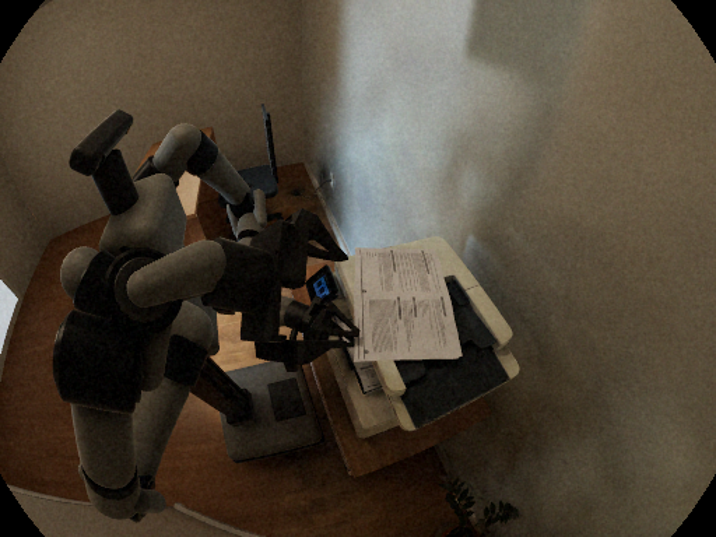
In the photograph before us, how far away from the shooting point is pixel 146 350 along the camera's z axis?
14.7 centimetres

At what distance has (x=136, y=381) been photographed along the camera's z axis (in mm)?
127

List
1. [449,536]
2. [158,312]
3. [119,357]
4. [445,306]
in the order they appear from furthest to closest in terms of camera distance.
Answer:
[449,536] > [445,306] > [158,312] > [119,357]

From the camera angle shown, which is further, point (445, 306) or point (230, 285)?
point (445, 306)

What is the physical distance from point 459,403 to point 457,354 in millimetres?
98

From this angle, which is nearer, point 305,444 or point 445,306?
point 445,306

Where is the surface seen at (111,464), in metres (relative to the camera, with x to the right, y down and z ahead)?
(-0.201, 0.160, 0.128)

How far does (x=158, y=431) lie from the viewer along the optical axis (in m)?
0.268

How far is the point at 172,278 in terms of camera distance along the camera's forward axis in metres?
0.150

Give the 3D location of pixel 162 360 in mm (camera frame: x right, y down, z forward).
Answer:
(-135, 63, 157)

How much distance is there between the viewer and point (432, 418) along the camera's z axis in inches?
18.18

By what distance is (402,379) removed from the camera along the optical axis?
48.6 centimetres

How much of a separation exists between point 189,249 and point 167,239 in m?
0.271

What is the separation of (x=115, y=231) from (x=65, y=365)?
305 millimetres

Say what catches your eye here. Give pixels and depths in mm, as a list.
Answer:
- green plant [455,530]: 849 mm
- white printer [413,390]: 499 mm

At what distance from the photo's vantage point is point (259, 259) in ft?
0.703

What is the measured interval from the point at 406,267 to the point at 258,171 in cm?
184.4

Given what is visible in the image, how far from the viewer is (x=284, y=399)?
1232mm
